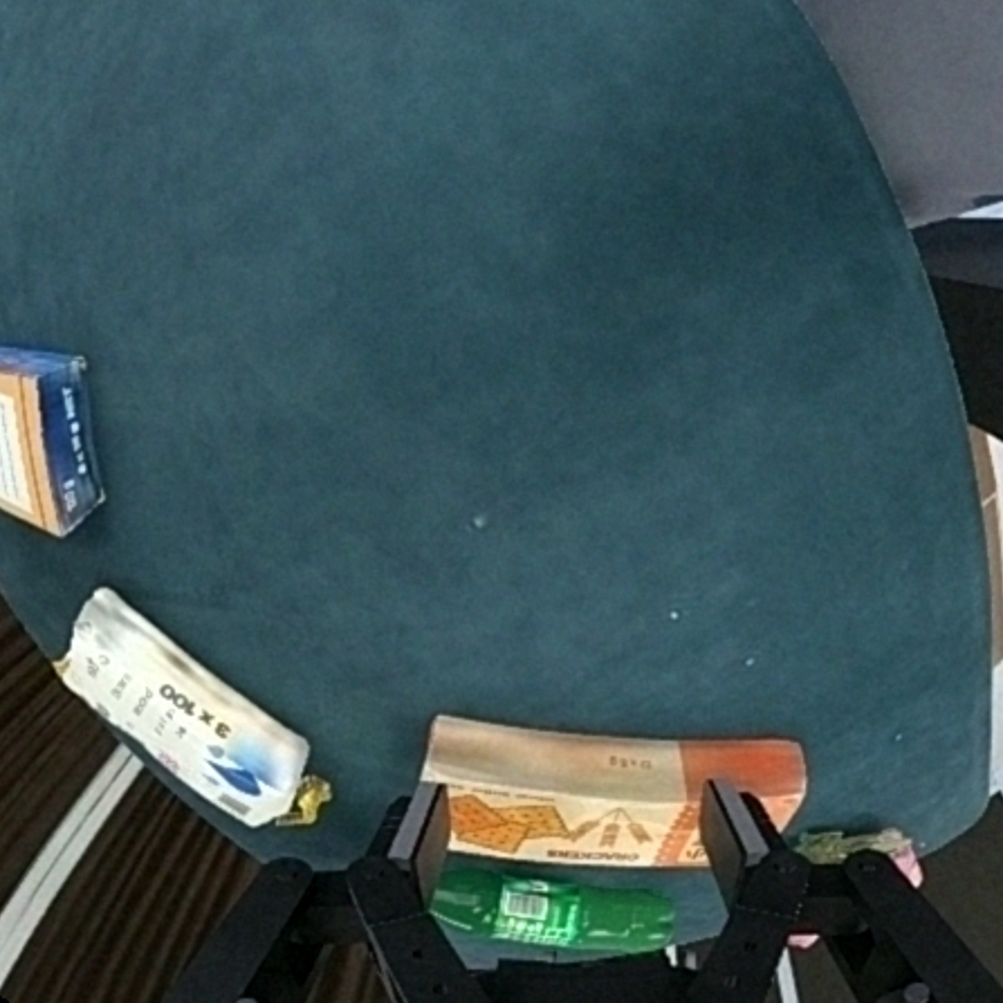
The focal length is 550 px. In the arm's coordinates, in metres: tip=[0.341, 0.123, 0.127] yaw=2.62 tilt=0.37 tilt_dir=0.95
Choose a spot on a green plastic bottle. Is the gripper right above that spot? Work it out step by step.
Green plastic bottle: at (627, 927)
Going straight down, the gripper lands at: (580, 569)
Offset right in the image ≈ 0.047 m
Offset up in the image ≈ -0.342 m
Image right, in the arm's axes = (cos(yaw), sin(yaw)) = (cos(2.62), sin(2.62)) = (-0.867, 0.498)
Image up, in the arm's axes = (-sin(yaw), cos(yaw)) = (-0.498, -0.867)
Move = offset right · image right + offset up · image up = 0.047 · (-0.867, 0.498) + (-0.342) · (-0.498, -0.867) = (0.130, 0.320) m
New position = tip + move = (0.341, 0.123) + (0.130, 0.320) = (0.471, 0.443) m
Distance to move = √(0.130² + 0.320²) = 0.345 m
Lined up (within 0.02 m)? 0.345 ≥ 0.02, so no
